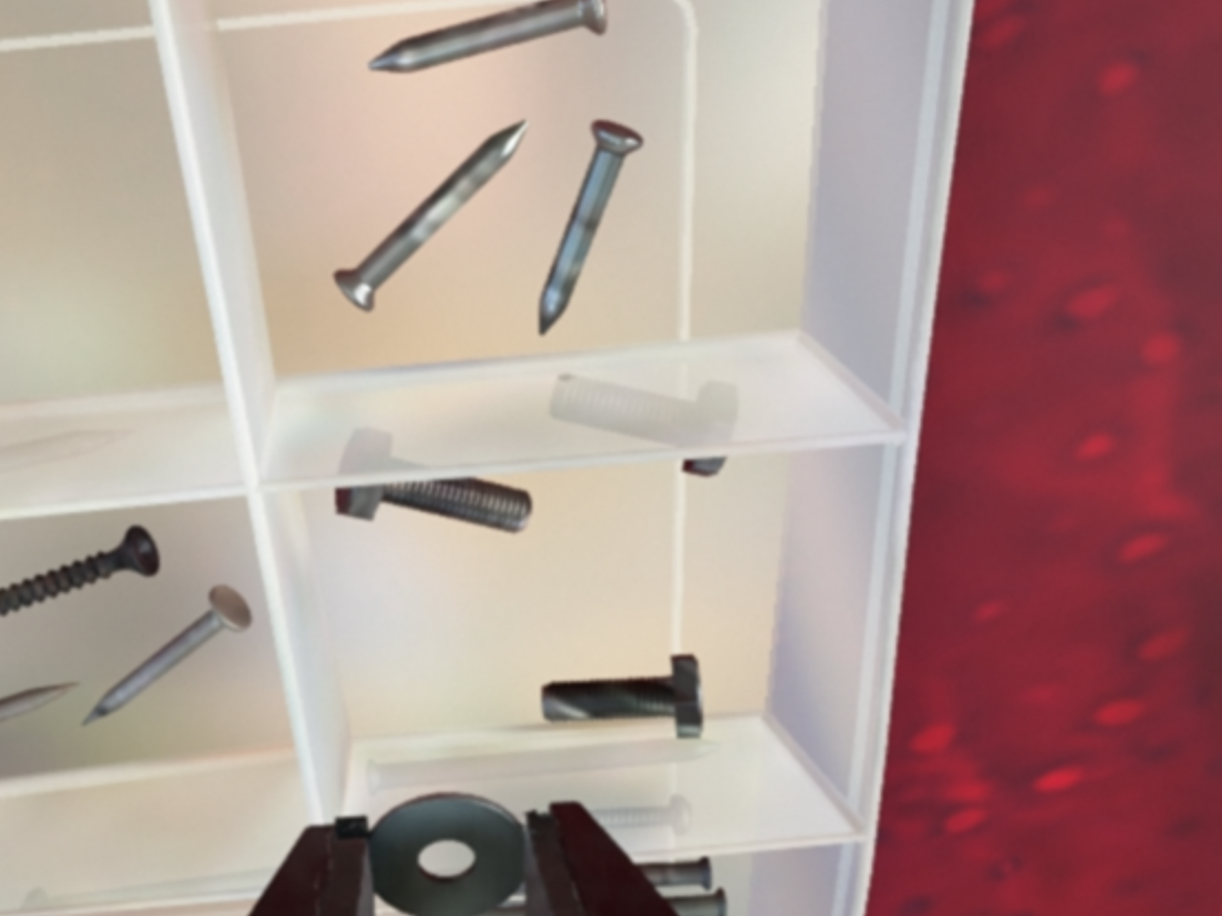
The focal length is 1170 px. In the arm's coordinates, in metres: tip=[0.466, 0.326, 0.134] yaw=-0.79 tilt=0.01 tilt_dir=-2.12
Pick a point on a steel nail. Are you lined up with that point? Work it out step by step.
Steel nail: at (584, 211)
Spot straight below the gripper: (430, 571)
Error right in the picture ~ 0.017 m
Error up in the picture ~ 0.044 m
Picture right, in the arm's axes = (cos(yaw), sin(yaw)) = (cos(-0.79), sin(-0.79)) = (0.704, -0.710)
Picture up, in the arm's axes = (-sin(yaw), cos(yaw)) = (0.710, 0.704)
Move = error right * picture right + error up * picture up = 0.017 * (0.704, -0.710) + 0.044 * (0.710, 0.704) = (0.043, 0.019) m
New position = tip + move = (0.466, 0.326) + (0.043, 0.019) = (0.509, 0.345) m
Length of the move = sqrt(0.043**2 + 0.019**2) = 0.047 m
Lined up (within 0.02 m)? 0.047 >= 0.02, so no
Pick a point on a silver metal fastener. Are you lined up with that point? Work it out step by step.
Silver metal fastener: at (393, 60)
Spot straight below the gripper: (430, 571)
Error right in the picture ~ -0.001 m
Error up in the picture ~ 0.059 m
Picture right, in the arm's axes = (cos(yaw), sin(yaw)) = (cos(-0.79), sin(-0.79)) = (0.704, -0.710)
Picture up, in the arm's axes = (-sin(yaw), cos(yaw)) = (0.710, 0.704)
Move = error right * picture right + error up * picture up = -0.001 * (0.704, -0.710) + 0.059 * (0.710, 0.704) = (0.041, 0.042) m
New position = tip + move = (0.466, 0.326) + (0.041, 0.042) = (0.507, 0.368) m
Length of the move = sqrt(0.041**2 + 0.042**2) = 0.059 m
Lined up (within 0.02 m)? 0.059 >= 0.02, so no
